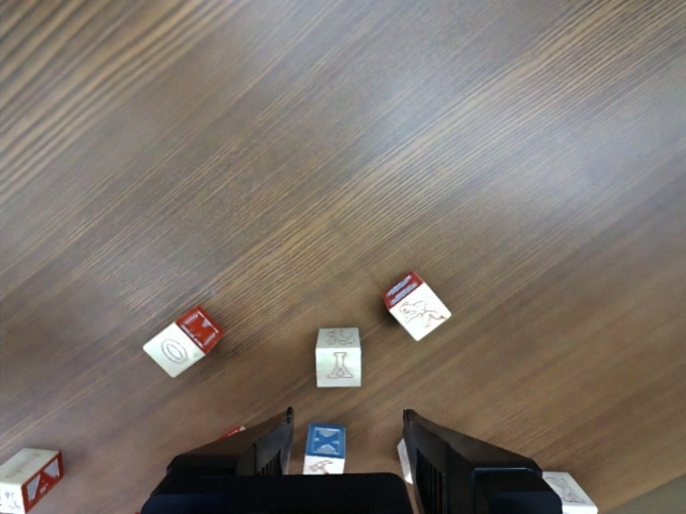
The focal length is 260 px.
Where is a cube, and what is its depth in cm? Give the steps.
Pixel: (345, 353)
Opposite edges: (338, 329), (338, 386)
Size in pixels = 386 - 329 = 57 px
Real size ≈ 3.9 cm
Depth = focal length * real size / size in pixels = 260 * 3.9 / 57 = 17.8 cm
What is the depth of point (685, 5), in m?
0.16
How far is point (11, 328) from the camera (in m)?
0.20
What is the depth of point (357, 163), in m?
0.18
